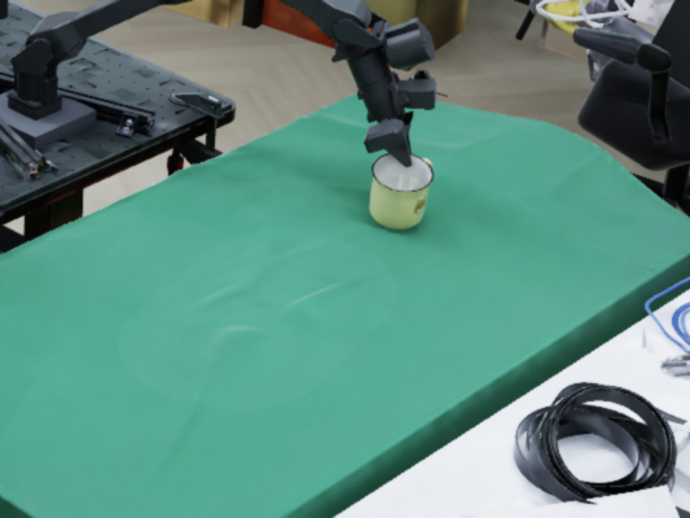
pixel (568, 17) vs the black coiled strap near (566, 415) closest: The black coiled strap near (566, 415).
the yellow mug near (400, 198) z distance from camera: 3.4 meters.
viewer distance to pixel (566, 25): 4.9 meters.
pixel (231, 299) distance from the yellow mug near (400, 198): 0.3 meters.
range to pixel (497, 336): 3.2 meters.
deeper of pixel (42, 302) and pixel (513, 126): Pixel (513, 126).
